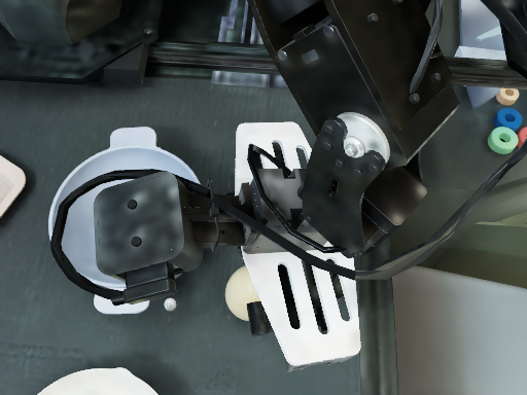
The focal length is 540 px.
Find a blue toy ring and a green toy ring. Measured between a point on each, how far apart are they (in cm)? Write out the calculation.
Blue toy ring: at (497, 121), depth ≈ 77.0 cm
Green toy ring: at (504, 149), depth ≈ 74.7 cm
Offset across the image ≈ 4.2 cm
Depth offset = 77.0 − 74.7 = 2.3 cm
Distance = √(offset across the image² + depth offset²) = √(4.2² + 2.3²) = 4.8 cm
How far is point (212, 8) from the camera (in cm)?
58.4
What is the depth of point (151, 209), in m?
0.266
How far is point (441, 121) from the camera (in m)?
0.210
